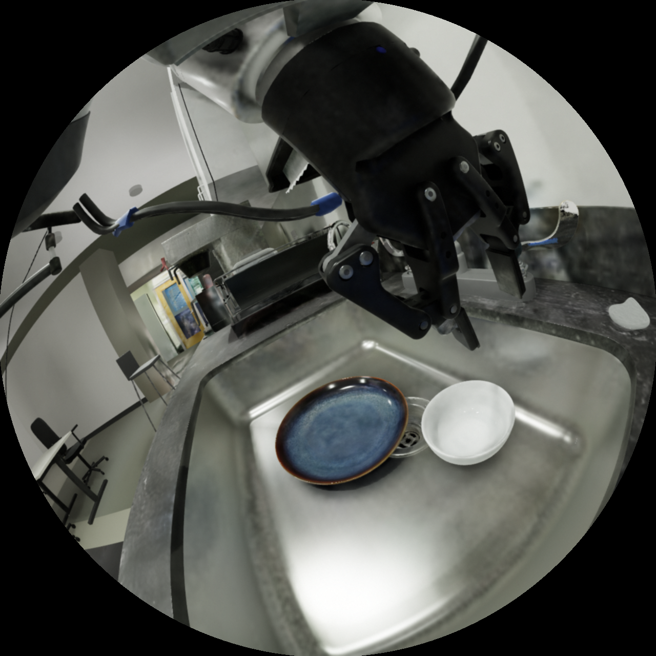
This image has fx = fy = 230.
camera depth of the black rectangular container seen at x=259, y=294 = 55.3 cm
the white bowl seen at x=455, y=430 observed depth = 25.0 cm
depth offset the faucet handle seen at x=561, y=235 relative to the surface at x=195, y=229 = -62.6 cm
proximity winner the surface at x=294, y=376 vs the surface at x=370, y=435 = the surface at x=370, y=435
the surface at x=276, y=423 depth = 43.1 cm
